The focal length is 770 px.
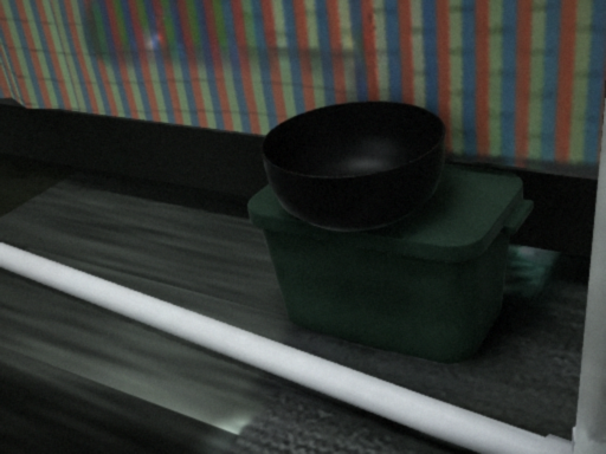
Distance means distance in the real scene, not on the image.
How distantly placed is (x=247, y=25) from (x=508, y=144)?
33.0 centimetres

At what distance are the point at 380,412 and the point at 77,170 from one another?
83.7 cm

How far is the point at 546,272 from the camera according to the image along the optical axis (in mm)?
911

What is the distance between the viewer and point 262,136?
111.1 cm

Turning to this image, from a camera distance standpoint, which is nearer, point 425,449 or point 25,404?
point 425,449

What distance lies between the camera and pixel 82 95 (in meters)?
1.097

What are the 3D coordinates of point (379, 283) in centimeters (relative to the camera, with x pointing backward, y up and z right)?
(-77.8, -5.7, 7.7)

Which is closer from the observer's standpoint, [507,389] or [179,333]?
[507,389]

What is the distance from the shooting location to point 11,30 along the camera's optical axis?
3.634 ft

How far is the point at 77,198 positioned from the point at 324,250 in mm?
615

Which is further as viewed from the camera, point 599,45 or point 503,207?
point 503,207

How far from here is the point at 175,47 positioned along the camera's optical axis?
3.168 feet

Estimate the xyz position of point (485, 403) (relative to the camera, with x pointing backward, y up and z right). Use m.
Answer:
(-0.739, -0.170, 0.176)

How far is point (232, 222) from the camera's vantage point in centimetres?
111.8

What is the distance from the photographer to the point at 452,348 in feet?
2.563

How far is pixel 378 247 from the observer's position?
2.441 feet

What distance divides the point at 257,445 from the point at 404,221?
257 millimetres
